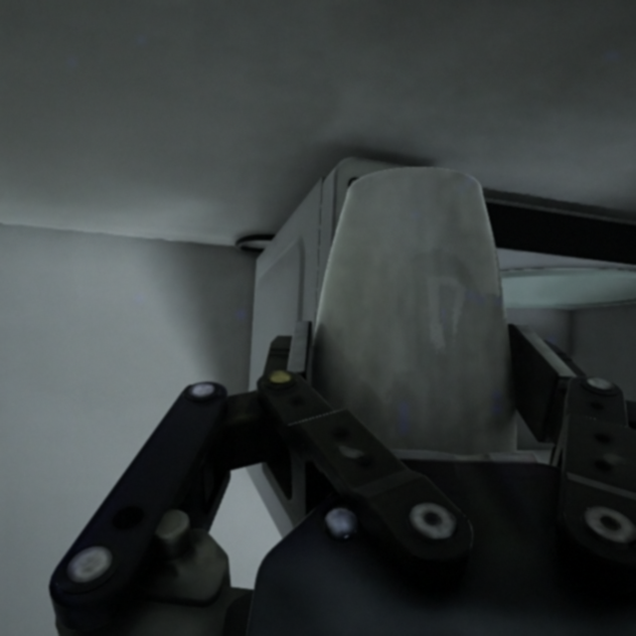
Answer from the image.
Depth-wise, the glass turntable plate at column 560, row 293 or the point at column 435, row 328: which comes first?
I'd say the point at column 435, row 328.
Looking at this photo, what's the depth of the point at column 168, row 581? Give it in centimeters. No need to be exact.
I'd say 7 cm.
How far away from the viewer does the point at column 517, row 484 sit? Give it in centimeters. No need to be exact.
About 8 cm.
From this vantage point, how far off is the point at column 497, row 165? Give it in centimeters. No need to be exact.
Estimated at 29 cm.
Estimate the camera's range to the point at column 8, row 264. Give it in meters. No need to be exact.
Around 0.48 m.
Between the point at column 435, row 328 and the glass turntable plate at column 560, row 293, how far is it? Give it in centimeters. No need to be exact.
Somewhere around 38 cm.
